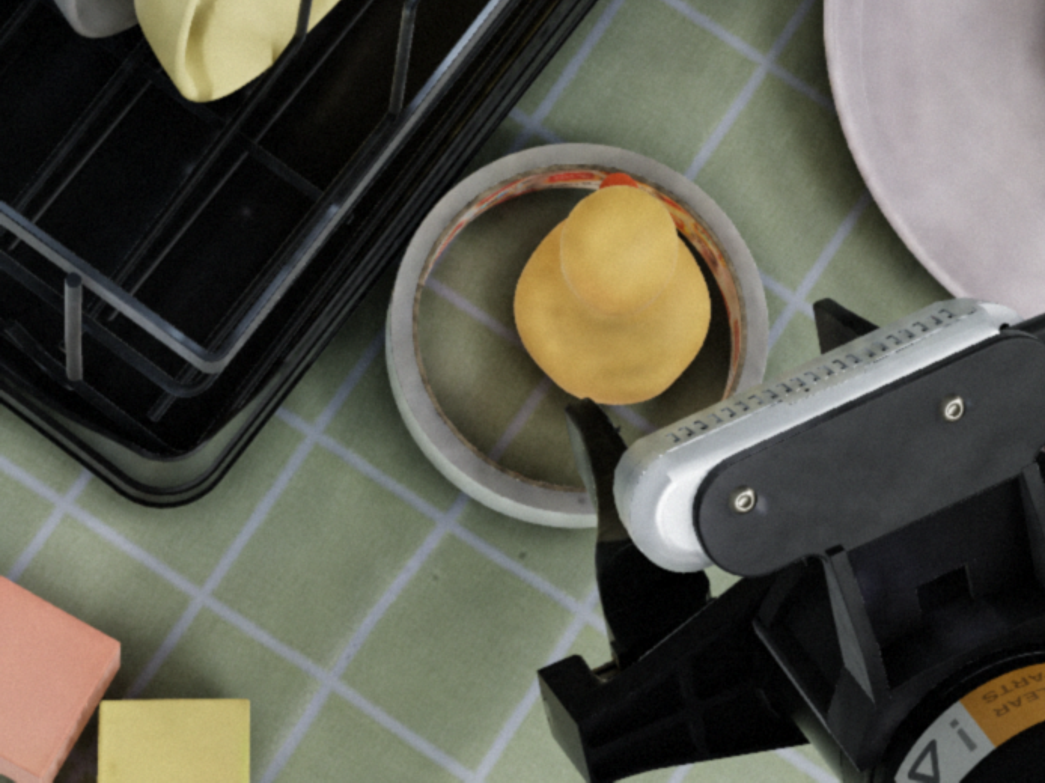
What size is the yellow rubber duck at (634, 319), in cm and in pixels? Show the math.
Actual span ≈ 4.7 cm
Opposite edges: (548, 233), (684, 369)
Apparent span = √((684 − 548)² + (369 − 233)²) = 192 px
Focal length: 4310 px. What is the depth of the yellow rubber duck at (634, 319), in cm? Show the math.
Distance from the camera = focal length × actual span ÷ apparent span = 4310 × 4.7 ÷ 192 = 105.5 cm
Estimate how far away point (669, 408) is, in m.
1.052
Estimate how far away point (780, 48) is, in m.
1.084
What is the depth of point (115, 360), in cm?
102.4
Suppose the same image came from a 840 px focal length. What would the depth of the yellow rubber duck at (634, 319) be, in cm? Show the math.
Distance from the camera = focal length × actual span ÷ apparent span = 840 × 4.7 ÷ 192 = 20.6 cm
